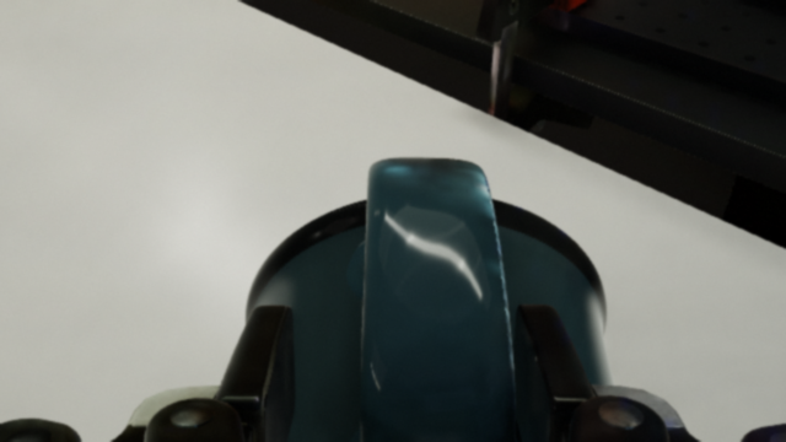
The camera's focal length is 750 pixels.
Operator: Needed: the hand-frame displacement taking the fingertips to the spot at pixel (725, 3). Measure in inches. Format: JSON Use signs: + is right and down and forward.
Robot: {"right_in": 7.6, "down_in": -2.3, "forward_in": 13.0}
Operator: Relative to the gripper, how far over to the left or right is the spot at pixel (728, 400) in inches? Format: JSON Positive means right.
Robot: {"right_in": 4.5}
Operator: What about the spot at pixel (660, 219), within 4.1 inches of the jaw tips? Format: JSON
Robot: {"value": false}
